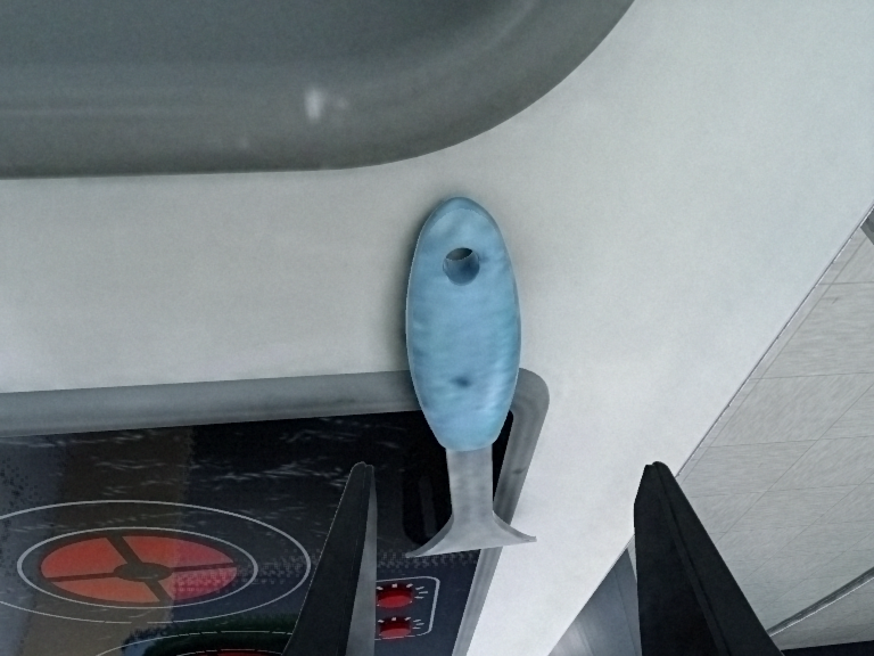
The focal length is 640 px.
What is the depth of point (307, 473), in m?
0.15
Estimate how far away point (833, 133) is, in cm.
9.4
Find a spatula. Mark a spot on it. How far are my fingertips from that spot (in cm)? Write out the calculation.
Where the fingertips would meet: pixel (507, 486), depth: about 10.2 cm
Spatula: pixel (463, 349), depth: about 10.5 cm
Ahead = object depth - fingertip depth = 10.5 - 10.2 = 0.3 cm
Right of the fingertips: about -0.7 cm
Down from the fingertips: about -2.2 cm
Distance = sqrt(ahead^2 + right^2 + down^2) = sqrt(0.3^2 + (-0.7)^2 + (-2.2)^2) = 2.3 cm
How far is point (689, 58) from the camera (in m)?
0.08
